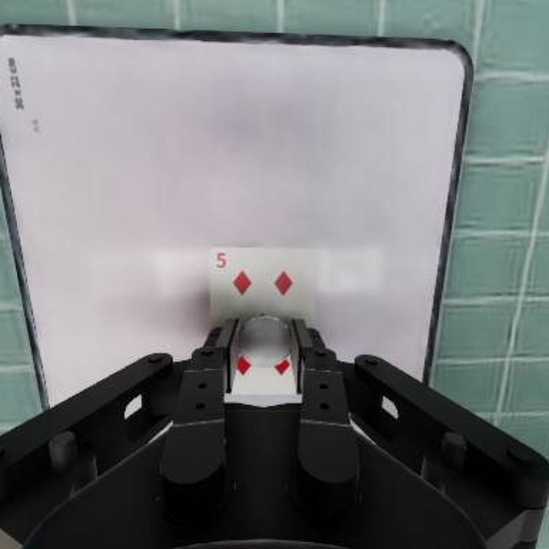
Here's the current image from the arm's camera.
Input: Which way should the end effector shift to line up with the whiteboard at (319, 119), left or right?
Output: Right
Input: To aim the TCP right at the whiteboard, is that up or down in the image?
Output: Up
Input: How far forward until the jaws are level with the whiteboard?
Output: 9 mm
